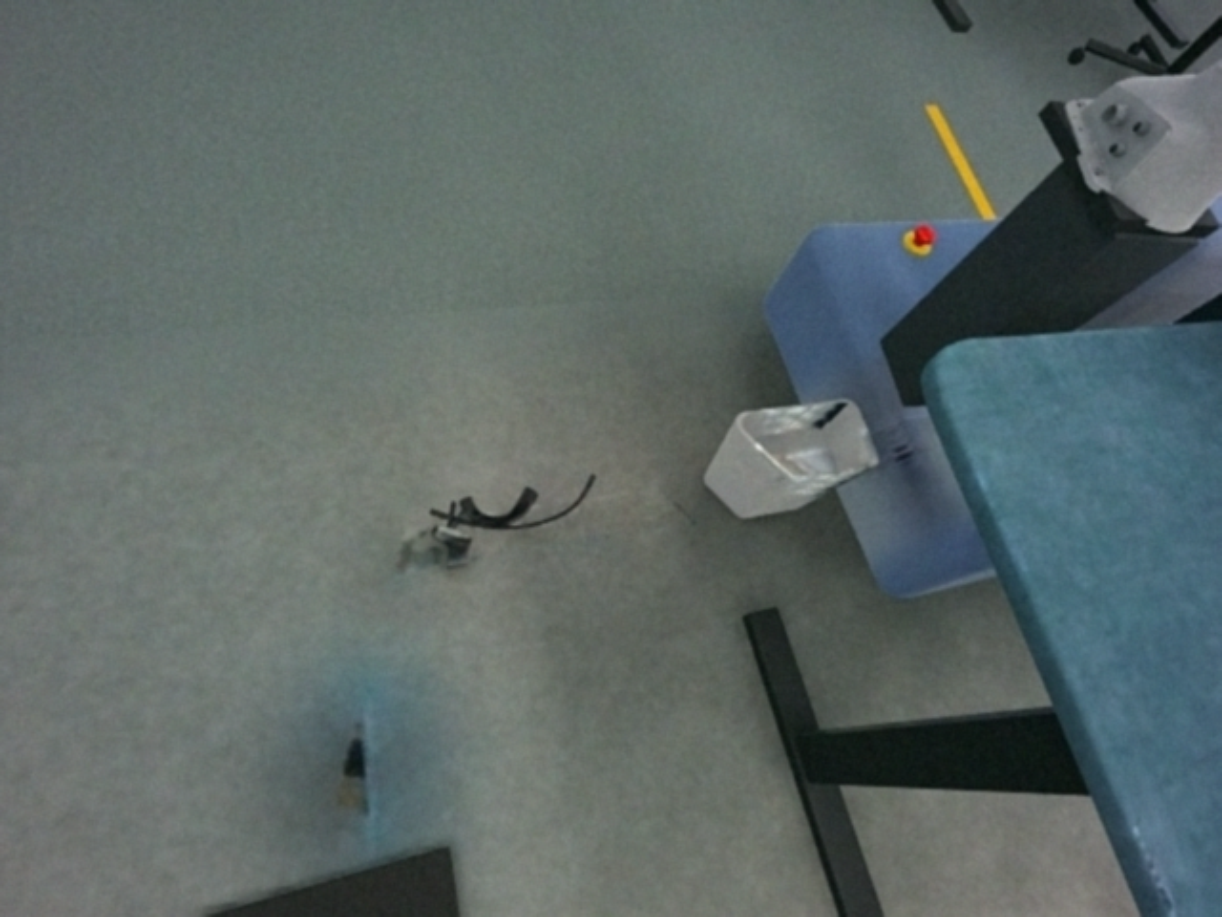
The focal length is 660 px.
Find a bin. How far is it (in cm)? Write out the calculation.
Location: (823, 440)
Edges: (706, 472), (872, 442)
Size in the image = √((872 − 706)² + (472 − 442)²) = 169 px
Physical size ≈ 32.3 cm
Distance = focal length × physical size ÷ size in the image = 660 × 32.3 ÷ 169 = 126.1 cm
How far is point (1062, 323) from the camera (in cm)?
98.1
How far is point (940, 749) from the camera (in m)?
0.844
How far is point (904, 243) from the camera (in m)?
1.367
